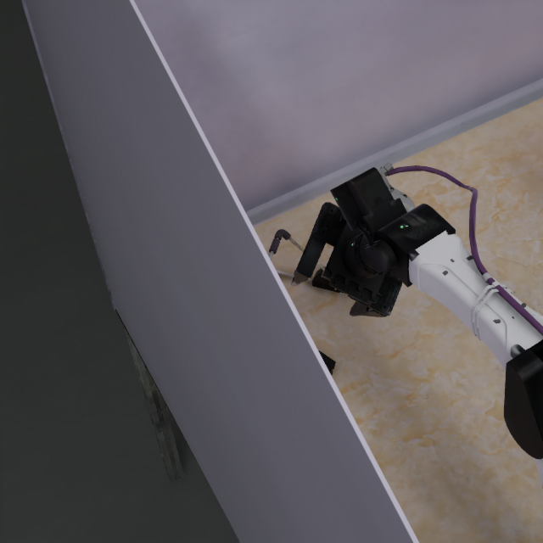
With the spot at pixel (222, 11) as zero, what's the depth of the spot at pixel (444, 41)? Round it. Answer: 1 ft
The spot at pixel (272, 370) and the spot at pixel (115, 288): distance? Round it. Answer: 3 ft
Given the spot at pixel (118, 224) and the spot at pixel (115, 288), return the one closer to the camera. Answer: the spot at pixel (118, 224)
